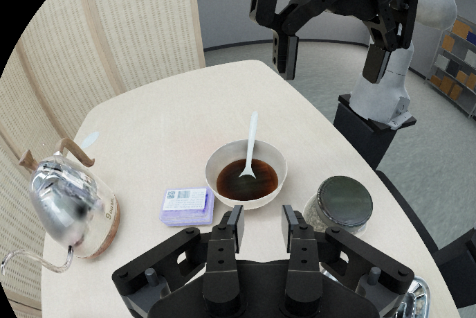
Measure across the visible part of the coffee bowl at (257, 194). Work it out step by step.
Actual size ≈ 11.7 cm
Edge pixels: (204, 174), (286, 174)
Apparent size = 286 − 204 = 82 px
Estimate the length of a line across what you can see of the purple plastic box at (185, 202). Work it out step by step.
Actual size ≈ 5.6 cm
Edge pixels: (185, 187), (187, 225)
Apparent size = √((187 − 185)² + (225 − 187)²) = 38 px
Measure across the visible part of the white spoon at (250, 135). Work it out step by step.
Actual size ≈ 10.4 cm
Edge pixels: (247, 174), (252, 112)
Apparent size = √((252 − 247)² + (174 − 112)²) = 62 px
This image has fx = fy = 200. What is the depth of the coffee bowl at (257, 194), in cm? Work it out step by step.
Depth = focal length × actual size ÷ apparent size = 200 × 11.7 ÷ 82 = 28.5 cm
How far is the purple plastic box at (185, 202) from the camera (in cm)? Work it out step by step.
Depth = focal length × actual size ÷ apparent size = 200 × 5.6 ÷ 38 = 29.5 cm
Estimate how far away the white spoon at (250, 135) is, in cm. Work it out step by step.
Depth = focal length × actual size ÷ apparent size = 200 × 10.4 ÷ 62 = 33.5 cm
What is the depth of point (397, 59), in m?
0.301
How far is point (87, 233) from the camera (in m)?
0.194
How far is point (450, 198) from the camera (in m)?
1.107
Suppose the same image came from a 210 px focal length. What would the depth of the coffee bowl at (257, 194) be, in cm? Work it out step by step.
Depth = focal length × actual size ÷ apparent size = 210 × 11.7 ÷ 82 = 30.0 cm
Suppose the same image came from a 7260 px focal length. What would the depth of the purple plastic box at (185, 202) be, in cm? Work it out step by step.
Depth = focal length × actual size ÷ apparent size = 7260 × 5.6 ÷ 38 = 1069.9 cm
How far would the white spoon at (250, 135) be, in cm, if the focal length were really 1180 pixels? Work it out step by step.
Depth = focal length × actual size ÷ apparent size = 1180 × 10.4 ÷ 62 = 197.9 cm
